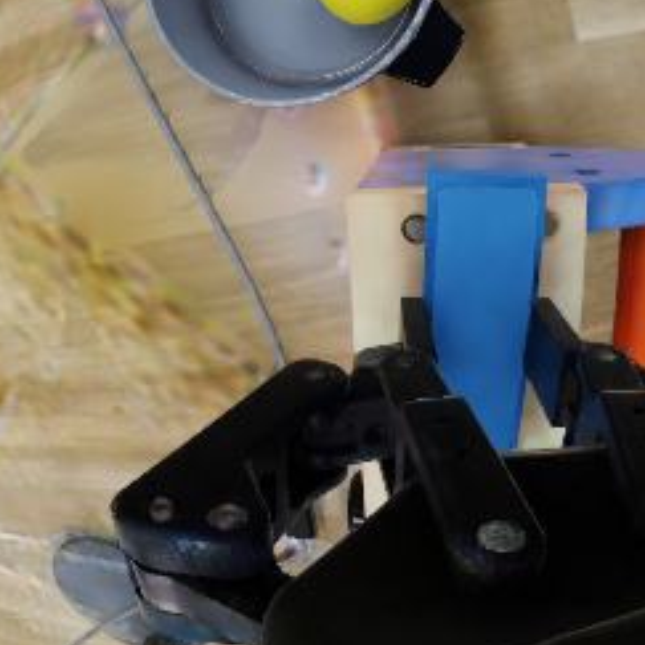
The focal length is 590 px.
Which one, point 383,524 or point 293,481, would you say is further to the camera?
point 293,481

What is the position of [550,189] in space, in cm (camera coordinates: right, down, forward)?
(6.4, -3.6, 15.3)

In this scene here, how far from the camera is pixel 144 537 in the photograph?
76 mm

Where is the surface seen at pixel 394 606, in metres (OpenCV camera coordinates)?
(0.008, 0.036, 0.068)

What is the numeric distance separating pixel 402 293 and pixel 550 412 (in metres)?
0.06

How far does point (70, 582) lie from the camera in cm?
45.9

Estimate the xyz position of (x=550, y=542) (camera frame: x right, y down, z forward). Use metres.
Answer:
(0.031, 0.032, 0.075)

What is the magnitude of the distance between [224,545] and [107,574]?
0.44 metres

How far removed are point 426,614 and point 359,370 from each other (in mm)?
70

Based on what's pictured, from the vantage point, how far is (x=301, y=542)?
0.38m

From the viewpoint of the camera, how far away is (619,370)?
4.41 inches

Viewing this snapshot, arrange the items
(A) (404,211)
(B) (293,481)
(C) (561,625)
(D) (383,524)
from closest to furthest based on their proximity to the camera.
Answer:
1. (C) (561,625)
2. (D) (383,524)
3. (B) (293,481)
4. (A) (404,211)

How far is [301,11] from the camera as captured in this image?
25.0cm

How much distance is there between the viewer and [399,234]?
0.545 feet

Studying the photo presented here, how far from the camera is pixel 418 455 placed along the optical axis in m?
0.09

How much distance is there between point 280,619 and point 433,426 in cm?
4.0

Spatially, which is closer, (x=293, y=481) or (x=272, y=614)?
(x=272, y=614)

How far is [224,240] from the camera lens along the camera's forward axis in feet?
0.99

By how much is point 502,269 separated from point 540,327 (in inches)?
0.73

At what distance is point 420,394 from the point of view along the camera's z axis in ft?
0.36

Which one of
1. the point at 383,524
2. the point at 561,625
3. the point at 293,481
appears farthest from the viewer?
the point at 293,481

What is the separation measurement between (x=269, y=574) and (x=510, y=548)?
34 millimetres

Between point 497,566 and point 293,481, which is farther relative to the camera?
point 293,481
